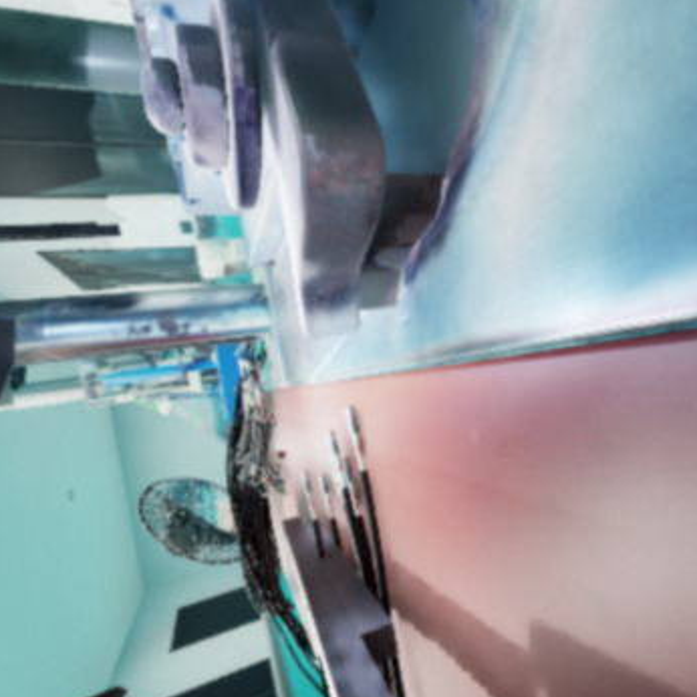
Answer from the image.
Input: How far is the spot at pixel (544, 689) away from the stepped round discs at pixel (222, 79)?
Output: Approximately 5.1 in.
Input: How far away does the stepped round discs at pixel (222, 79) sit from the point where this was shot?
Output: Approximately 3.7 in.
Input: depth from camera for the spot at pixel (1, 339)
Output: Approximately 11.4 in.
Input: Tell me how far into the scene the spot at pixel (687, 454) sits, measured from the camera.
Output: Approximately 1.7 in.
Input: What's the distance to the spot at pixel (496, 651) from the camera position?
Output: Approximately 3.4 in.
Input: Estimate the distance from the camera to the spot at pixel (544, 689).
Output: Approximately 2.8 in.
